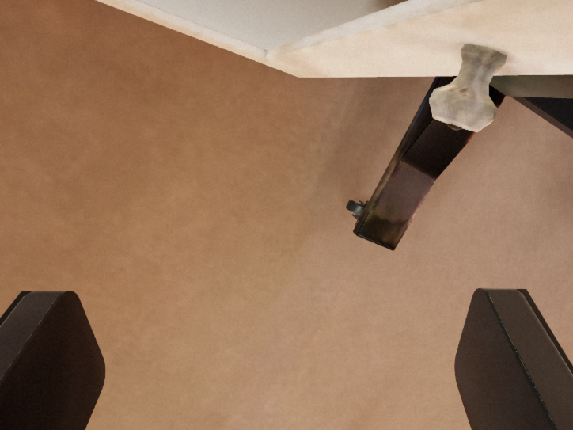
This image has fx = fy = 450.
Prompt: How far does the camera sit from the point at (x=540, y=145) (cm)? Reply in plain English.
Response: The point at (x=540, y=145) appears at a camera distance of 82.4cm.

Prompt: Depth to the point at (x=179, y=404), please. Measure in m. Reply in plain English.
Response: The point at (x=179, y=404) lies at roughly 0.826m from the camera.

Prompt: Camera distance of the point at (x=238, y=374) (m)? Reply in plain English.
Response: The estimated depth of the point at (x=238, y=374) from the camera is 0.834m.

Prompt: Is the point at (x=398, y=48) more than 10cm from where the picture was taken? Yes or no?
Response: Yes

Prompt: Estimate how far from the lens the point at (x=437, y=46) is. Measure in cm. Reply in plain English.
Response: The point at (x=437, y=46) lies at roughly 19.7cm from the camera.

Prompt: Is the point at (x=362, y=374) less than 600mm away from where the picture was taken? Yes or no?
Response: No

